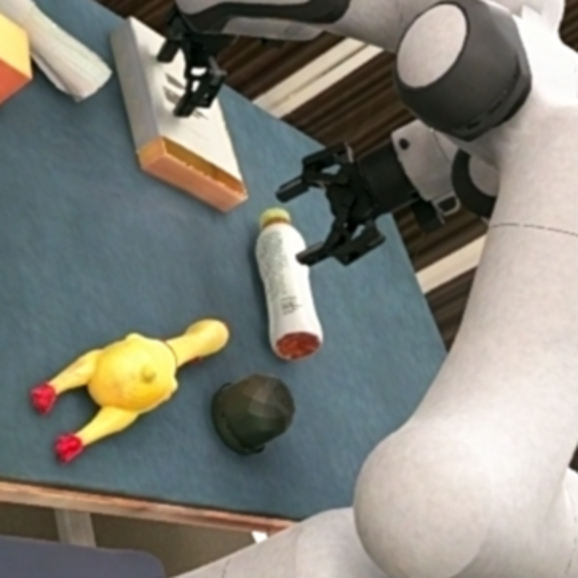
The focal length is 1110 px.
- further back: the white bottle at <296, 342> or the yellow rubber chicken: white bottle
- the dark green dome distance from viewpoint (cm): 117
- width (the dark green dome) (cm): 8
